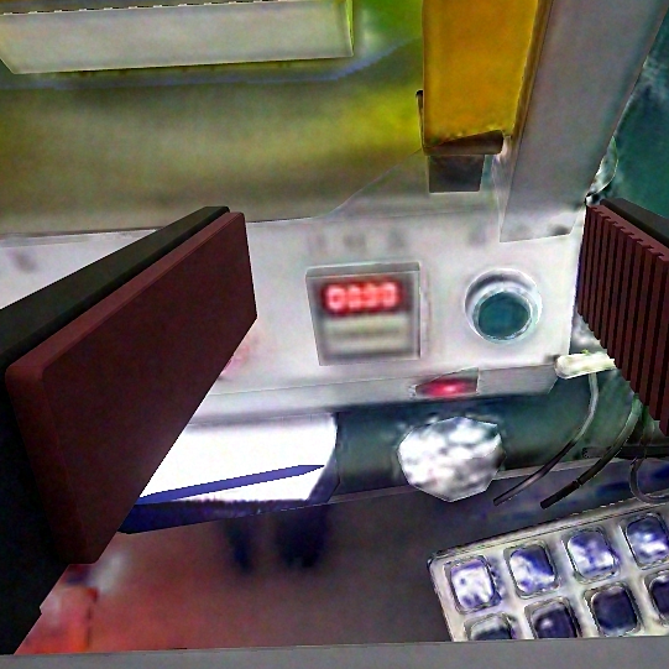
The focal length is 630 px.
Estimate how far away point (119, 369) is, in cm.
6.7
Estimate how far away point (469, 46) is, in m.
0.180
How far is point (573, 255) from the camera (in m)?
0.279
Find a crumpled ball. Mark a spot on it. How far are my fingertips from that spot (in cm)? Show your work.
Where the fingertips would meet: at (416, 256), depth ≈ 12.5 cm
Crumpled ball: at (456, 443), depth ≈ 35.7 cm
Ahead = object depth − fingertip depth = 35.7 − 12.5 = 23.2 cm
Right of the fingertips ≈ 1.8 cm
Down from the fingertips ≈ 7.4 cm
Total distance = √(ahead² + right² + down²) = √(23.2² + 1.8² + 7.4²) = 24.4 cm
